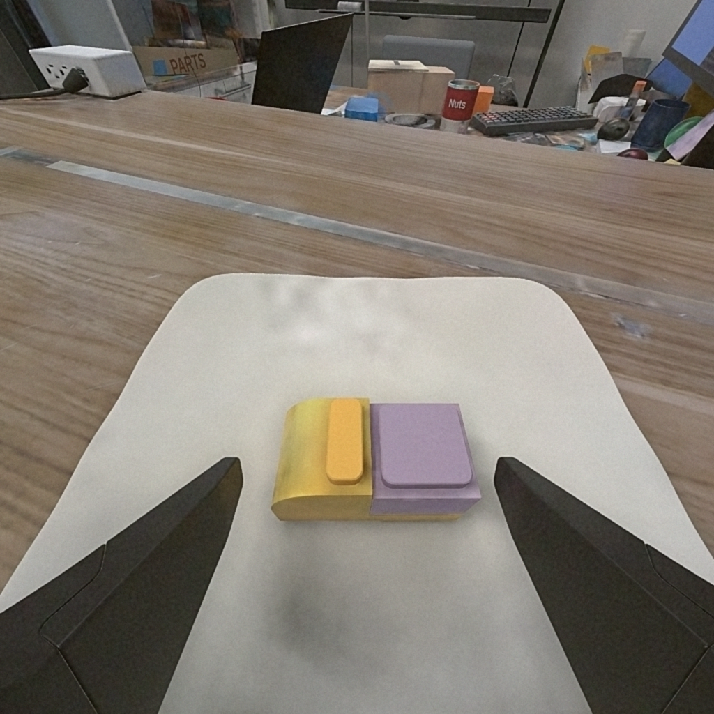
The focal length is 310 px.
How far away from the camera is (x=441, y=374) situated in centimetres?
15.3

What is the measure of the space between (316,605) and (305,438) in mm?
53

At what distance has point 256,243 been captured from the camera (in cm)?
23.5

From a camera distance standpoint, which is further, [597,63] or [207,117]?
[597,63]

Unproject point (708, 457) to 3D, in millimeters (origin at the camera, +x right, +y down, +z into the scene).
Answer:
(153, 44, 135)

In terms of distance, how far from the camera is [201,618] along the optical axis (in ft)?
0.309

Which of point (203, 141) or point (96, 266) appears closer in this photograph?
point (96, 266)

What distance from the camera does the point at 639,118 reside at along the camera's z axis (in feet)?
3.296

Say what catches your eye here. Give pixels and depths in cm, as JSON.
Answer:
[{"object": "dark blue mug", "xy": [650, 133], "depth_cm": 71.3}, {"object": "dark grey keyboard", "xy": [564, 118], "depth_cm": 79.8}, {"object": "black laptop", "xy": [282, 52], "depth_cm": 51.8}, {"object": "white power outlet box", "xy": [108, 77], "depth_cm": 45.6}]

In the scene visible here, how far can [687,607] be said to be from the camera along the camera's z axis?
0.151 ft

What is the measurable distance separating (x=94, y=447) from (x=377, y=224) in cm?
22.9

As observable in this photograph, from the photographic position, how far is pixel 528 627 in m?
0.094

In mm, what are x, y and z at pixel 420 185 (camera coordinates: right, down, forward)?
(62, -166, 299)

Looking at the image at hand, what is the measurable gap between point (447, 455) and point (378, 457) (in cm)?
2.1

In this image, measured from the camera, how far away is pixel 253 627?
94 mm

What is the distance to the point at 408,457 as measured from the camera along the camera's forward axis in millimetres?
93

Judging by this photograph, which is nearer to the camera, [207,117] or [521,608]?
[521,608]

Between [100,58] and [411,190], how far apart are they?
1.693 ft
